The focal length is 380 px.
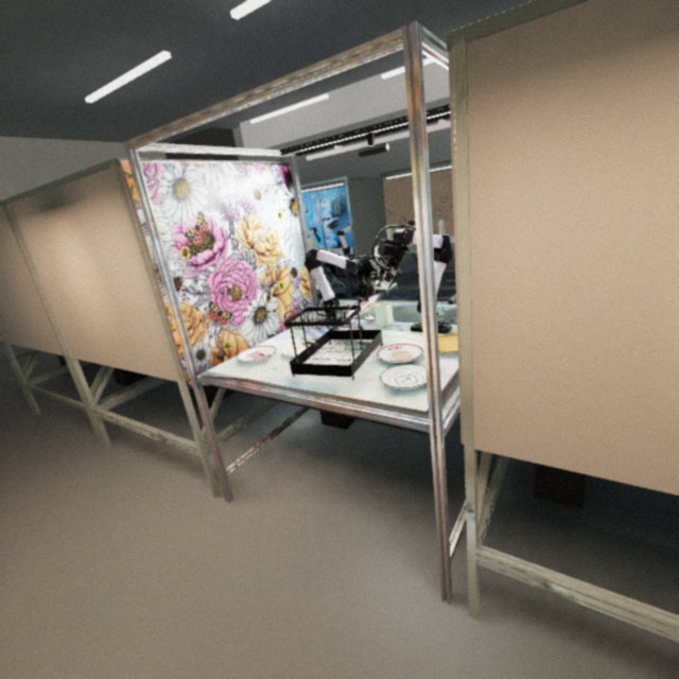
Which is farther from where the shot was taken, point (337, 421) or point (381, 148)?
point (337, 421)

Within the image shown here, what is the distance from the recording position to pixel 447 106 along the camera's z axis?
1.642 m

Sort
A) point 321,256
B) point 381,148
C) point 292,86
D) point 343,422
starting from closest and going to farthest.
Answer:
point 292,86
point 381,148
point 321,256
point 343,422

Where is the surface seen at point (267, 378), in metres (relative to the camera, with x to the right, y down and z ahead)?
(-0.309, 0.167, 1.623)

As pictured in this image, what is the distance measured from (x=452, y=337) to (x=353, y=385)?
0.572 meters

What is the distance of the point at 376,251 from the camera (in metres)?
2.655

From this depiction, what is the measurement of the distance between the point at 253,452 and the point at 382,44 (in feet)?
6.474

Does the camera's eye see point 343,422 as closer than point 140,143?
No

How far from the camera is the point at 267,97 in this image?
107.8cm

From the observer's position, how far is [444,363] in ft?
4.995

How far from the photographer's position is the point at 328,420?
2627 mm

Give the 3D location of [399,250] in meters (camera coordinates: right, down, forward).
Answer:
(0.267, -0.395, 1.680)

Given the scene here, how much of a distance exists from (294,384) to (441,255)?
917 mm

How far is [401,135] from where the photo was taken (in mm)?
1913

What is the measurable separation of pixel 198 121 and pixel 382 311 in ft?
3.947

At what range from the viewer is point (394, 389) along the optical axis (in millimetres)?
1370

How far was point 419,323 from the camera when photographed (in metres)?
1.994

